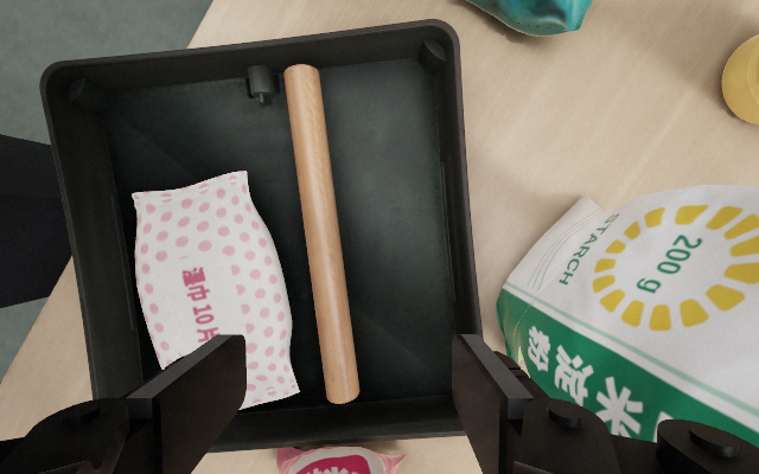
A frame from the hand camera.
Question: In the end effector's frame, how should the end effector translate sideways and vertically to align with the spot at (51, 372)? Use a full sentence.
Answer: Aligning the claw with the spot at (51, 372) in the tool frame takes 26.6 centimetres left and 8.4 centimetres down.

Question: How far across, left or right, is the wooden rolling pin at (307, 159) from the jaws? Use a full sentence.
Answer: The sideways correction needed to align the end effector with the wooden rolling pin at (307, 159) is 4.0 centimetres left.

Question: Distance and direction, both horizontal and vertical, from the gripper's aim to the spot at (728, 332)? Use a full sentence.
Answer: The lateral and vertical move bringing the gripper in line with the spot at (728, 332) is 12.6 centimetres right and 0.7 centimetres up.

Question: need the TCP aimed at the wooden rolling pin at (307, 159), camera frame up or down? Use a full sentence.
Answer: To be aimed dead at the wooden rolling pin at (307, 159), I should move in my camera view up.

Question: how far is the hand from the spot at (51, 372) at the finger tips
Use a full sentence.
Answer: The separation between the fingertips and the spot at (51, 372) measures 32.4 centimetres.

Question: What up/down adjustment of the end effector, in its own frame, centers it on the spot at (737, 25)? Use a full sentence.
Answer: In gripper coordinates, the vertical delta from the gripper's pointing axis to the spot at (737, 25) is 18.7 centimetres up.

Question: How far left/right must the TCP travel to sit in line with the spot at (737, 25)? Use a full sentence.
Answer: To be in line with the spot at (737, 25), the fingertips should slide 27.1 centimetres right.

